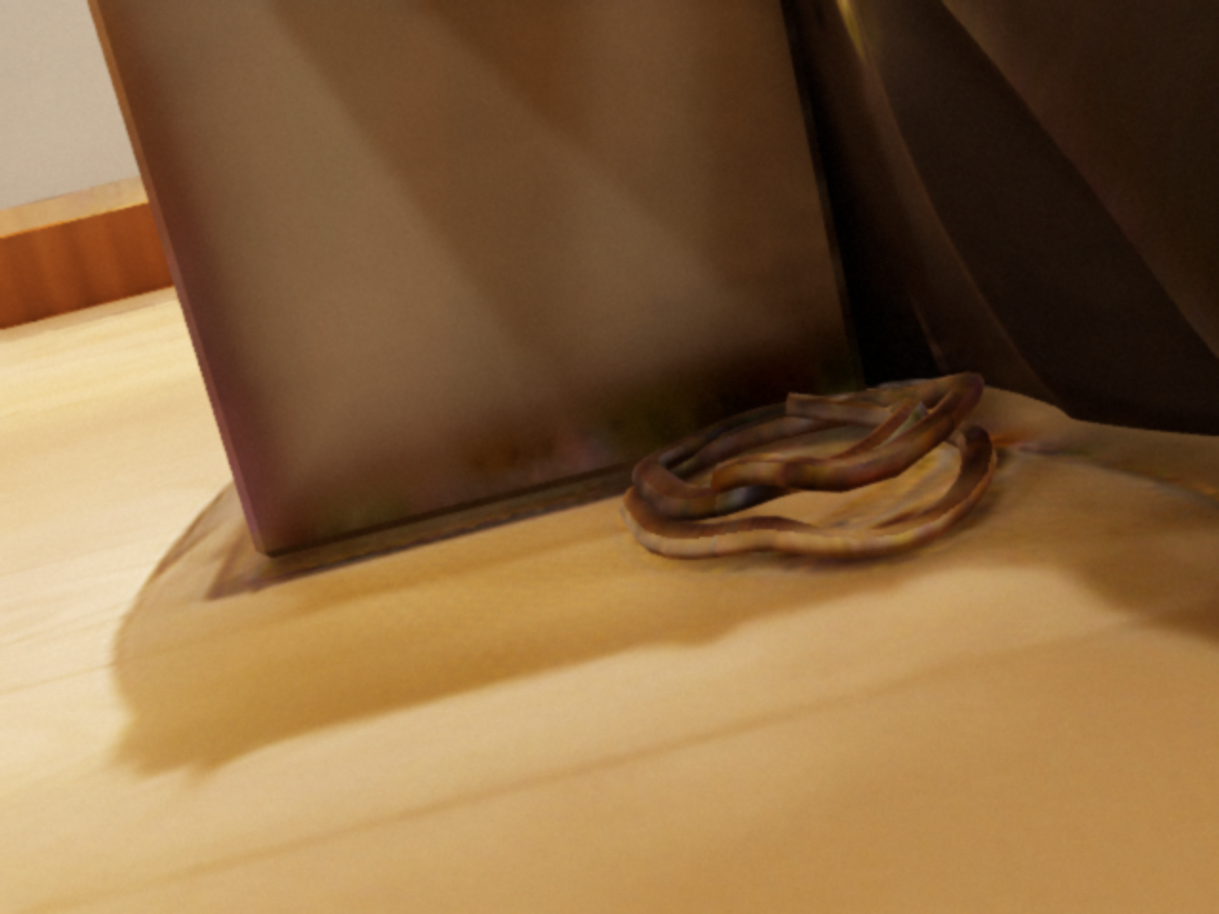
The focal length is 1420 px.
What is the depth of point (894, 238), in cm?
35.0
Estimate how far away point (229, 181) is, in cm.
34.3
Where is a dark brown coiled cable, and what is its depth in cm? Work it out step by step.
Position in the image: (953, 398)
Endpoints: (622, 499), (995, 455)
Size in the image = sqrt((995 - 622)**2 + (499 - 455)**2) = 376 px
Real size ~ 8.4 cm
Depth = focal length * real size / size in the image = 1420 * 8.4 / 376 = 31.7 cm
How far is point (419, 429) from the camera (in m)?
0.362
